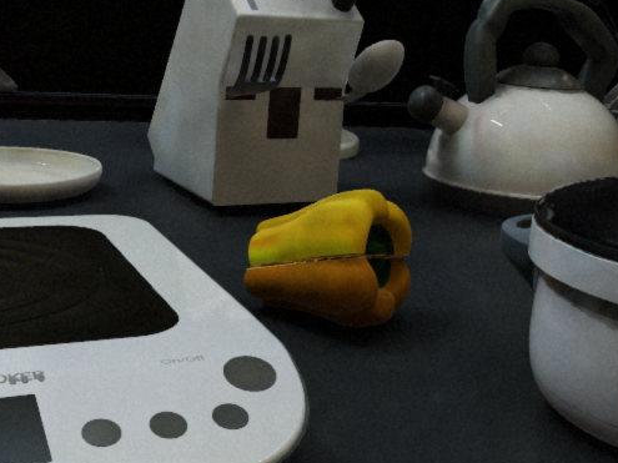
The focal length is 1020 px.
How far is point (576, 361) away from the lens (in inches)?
11.22

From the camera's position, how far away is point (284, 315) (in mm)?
384

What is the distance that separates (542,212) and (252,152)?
24.7cm

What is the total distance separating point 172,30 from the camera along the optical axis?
82.4 centimetres

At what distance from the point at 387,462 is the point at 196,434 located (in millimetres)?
70

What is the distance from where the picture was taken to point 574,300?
286mm

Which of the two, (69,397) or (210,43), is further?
(210,43)

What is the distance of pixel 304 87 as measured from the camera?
530 mm

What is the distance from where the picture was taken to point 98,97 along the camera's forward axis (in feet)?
2.608

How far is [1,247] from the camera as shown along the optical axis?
1.061ft

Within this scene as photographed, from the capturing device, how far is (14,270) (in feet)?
0.990

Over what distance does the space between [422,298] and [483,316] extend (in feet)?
0.093

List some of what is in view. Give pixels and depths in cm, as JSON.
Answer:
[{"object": "white induction cooker", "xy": [105, 332], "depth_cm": 25.7}]

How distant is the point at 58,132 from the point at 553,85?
356 mm

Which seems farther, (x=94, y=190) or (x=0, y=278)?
(x=94, y=190)

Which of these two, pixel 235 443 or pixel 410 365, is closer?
pixel 235 443

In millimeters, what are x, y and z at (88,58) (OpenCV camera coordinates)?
(-173, -136, 809)

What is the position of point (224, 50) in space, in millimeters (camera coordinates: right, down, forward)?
(-42, -89, 504)
